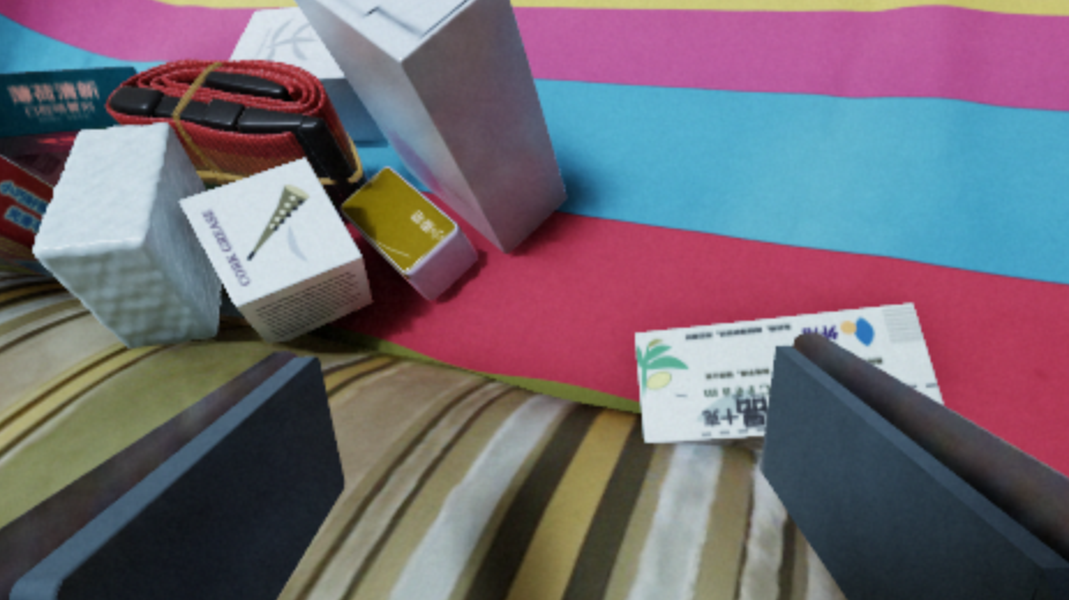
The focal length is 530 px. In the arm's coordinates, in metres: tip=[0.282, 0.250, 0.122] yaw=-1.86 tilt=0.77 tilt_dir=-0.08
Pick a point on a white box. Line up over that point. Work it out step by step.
White box: pixel (442, 8)
Where the gripper would land: (599, 476)
Offset right in the picture ≈ -0.025 m
Offset up in the picture ≈ 0.105 m
Picture right, in the arm's axes = (cos(yaw), sin(yaw)) = (cos(-1.86), sin(-1.86)) = (-0.285, -0.958)
Picture up, in the arm's axes = (-sin(yaw), cos(yaw)) = (0.958, -0.285)
Move = offset right × picture right + offset up × picture up = -0.025 × (-0.285, -0.958) + 0.105 × (0.958, -0.285) = (0.108, -0.006) m
Goal = tip + move = (0.282, 0.250) + (0.108, -0.006) = (0.390, 0.244) m
Length of the move = √(0.108² + (-0.006)²) = 0.108 m
Lined up before the move (within 0.02 m)? 0.108 ≥ 0.02, so no
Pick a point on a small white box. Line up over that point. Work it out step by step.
Small white box: pixel (280, 243)
Where the gripper would land: (599, 476)
Offset right in the picture ≈ -0.092 m
Offset up in the picture ≈ 0.075 m
Picture right, in the arm's axes = (cos(yaw), sin(yaw)) = (cos(-1.86), sin(-1.86)) = (-0.285, -0.958)
Picture up, in the arm's axes = (-sin(yaw), cos(yaw)) = (0.958, -0.285)
Move = offset right × picture right + offset up × picture up = -0.092 × (-0.285, -0.958) + 0.075 × (0.958, -0.285) = (0.098, 0.067) m
Goal = tip + move = (0.282, 0.250) + (0.098, 0.067) = (0.380, 0.317) m
Length of the move = √(0.098² + 0.067²) = 0.119 m
Lined up before the move (within 0.02 m)? 0.119 ≥ 0.02, so no
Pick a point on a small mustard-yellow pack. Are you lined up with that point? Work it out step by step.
Small mustard-yellow pack: pixel (430, 231)
Where the gripper would land: (599, 476)
Offset right in the picture ≈ -0.055 m
Offset up in the picture ≈ 0.090 m
Picture right, in the arm's axes = (cos(yaw), sin(yaw)) = (cos(-1.86), sin(-1.86)) = (-0.285, -0.958)
Picture up, in the arm's axes = (-sin(yaw), cos(yaw)) = (0.958, -0.285)
Move = offset right × picture right + offset up × picture up = -0.055 × (-0.285, -0.958) + 0.090 × (0.958, -0.285) = (0.102, 0.027) m
Goal = tip + move = (0.282, 0.250) + (0.102, 0.027) = (0.384, 0.277) m
Length of the move = √(0.102² + 0.027²) = 0.106 m
Lined up (within 0.02 m)? 0.106 ≥ 0.02, so no
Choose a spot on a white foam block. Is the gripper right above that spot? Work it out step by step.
White foam block: pixel (130, 192)
Where the gripper would land: (599, 476)
Offset right in the picture ≈ -0.125 m
Offset up in the picture ≈ 0.084 m
Picture right, in the arm's axes = (cos(yaw), sin(yaw)) = (cos(-1.86), sin(-1.86)) = (-0.285, -0.958)
Picture up, in the arm's axes = (-sin(yaw), cos(yaw)) = (0.958, -0.285)
Move = offset right × picture right + offset up × picture up = -0.125 × (-0.285, -0.958) + 0.084 × (0.958, -0.285) = (0.116, 0.096) m
Goal = tip + move = (0.282, 0.250) + (0.116, 0.096) = (0.398, 0.346) m
Length of the move = √(0.116² + 0.096²) = 0.151 m
Lined up (within 0.02 m)? 0.151 ≥ 0.02, so no
